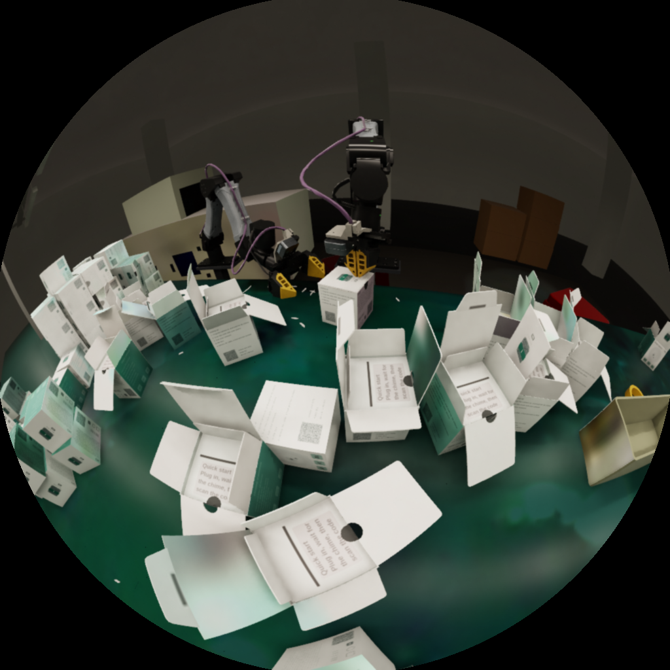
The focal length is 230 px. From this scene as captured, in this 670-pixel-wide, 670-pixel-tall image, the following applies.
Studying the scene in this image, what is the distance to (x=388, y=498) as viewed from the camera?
18.4 cm

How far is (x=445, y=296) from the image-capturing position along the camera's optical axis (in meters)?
0.58

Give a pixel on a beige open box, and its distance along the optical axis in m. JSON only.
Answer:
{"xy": [583, 431], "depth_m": 0.232}

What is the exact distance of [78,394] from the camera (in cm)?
34.5

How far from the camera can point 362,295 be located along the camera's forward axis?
0.46 m

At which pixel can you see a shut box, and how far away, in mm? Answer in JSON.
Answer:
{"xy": [309, 432], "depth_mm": 249}

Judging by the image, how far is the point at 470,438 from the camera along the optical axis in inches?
8.64

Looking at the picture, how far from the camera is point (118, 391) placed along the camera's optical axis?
363mm

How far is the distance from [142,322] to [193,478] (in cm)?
48.5

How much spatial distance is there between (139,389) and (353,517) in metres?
0.50

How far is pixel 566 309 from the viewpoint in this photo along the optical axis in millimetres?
262

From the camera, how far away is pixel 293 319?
542mm

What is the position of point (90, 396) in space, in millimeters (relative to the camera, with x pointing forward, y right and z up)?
(374, -668, -169)

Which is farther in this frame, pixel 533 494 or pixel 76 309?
pixel 76 309

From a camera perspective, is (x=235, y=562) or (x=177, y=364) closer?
(x=235, y=562)

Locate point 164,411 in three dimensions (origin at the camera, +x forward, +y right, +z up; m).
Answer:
(0.361, -0.336, -0.152)

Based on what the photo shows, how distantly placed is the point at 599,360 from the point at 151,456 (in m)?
0.81

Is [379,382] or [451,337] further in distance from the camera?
[379,382]

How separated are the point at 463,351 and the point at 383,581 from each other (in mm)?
315

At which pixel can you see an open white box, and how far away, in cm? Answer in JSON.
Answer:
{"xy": [237, 327], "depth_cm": 40.7}
